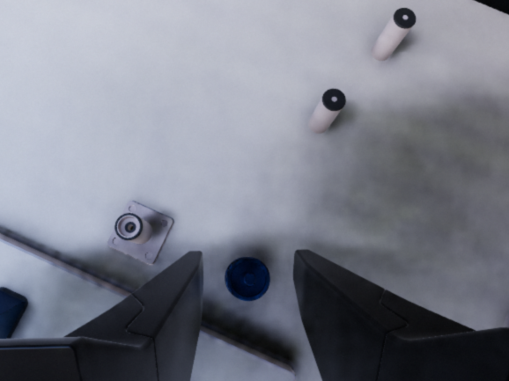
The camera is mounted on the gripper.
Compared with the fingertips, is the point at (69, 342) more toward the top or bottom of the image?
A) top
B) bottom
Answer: B) bottom
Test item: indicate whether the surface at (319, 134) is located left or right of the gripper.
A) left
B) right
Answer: B) right
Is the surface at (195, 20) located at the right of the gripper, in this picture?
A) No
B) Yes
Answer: A) No
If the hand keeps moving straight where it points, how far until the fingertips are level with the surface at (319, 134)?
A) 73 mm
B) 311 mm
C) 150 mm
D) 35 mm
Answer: D) 35 mm
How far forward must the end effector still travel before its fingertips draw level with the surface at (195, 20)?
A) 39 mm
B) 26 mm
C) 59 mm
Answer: C) 59 mm
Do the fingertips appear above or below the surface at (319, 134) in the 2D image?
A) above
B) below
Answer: B) below
